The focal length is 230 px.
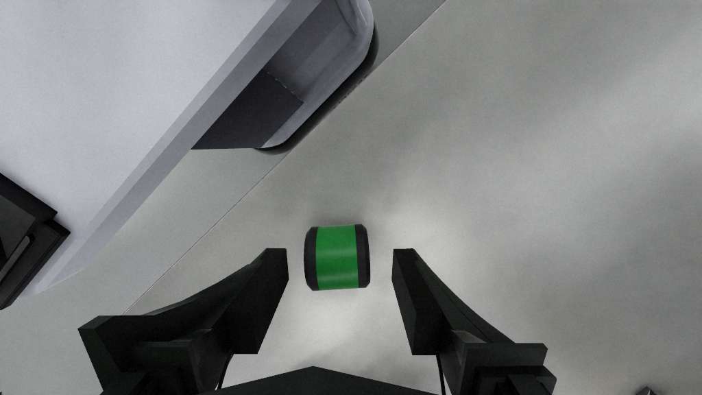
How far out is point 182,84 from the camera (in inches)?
6.71

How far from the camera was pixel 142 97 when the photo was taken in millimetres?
172

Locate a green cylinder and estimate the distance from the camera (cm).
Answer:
(325, 258), 12.1 cm

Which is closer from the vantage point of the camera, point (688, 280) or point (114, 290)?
point (688, 280)

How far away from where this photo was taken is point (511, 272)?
0.554ft

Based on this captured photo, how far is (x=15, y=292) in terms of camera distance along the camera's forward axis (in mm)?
206

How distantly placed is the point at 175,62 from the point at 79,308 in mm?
1648

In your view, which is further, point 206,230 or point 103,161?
point 206,230

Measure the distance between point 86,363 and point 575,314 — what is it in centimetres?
203.4

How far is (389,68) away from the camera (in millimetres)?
129

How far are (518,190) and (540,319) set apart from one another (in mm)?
115

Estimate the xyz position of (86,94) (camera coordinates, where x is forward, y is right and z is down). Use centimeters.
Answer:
(17.0, -20.0, -7.8)

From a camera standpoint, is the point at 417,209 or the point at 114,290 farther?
the point at 114,290

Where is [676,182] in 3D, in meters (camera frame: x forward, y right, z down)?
(0.152, 0.220, -0.010)

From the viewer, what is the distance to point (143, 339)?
0.205 feet

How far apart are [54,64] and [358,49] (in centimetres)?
54.6

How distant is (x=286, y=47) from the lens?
14.11 inches

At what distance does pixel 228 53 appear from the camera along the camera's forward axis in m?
0.166
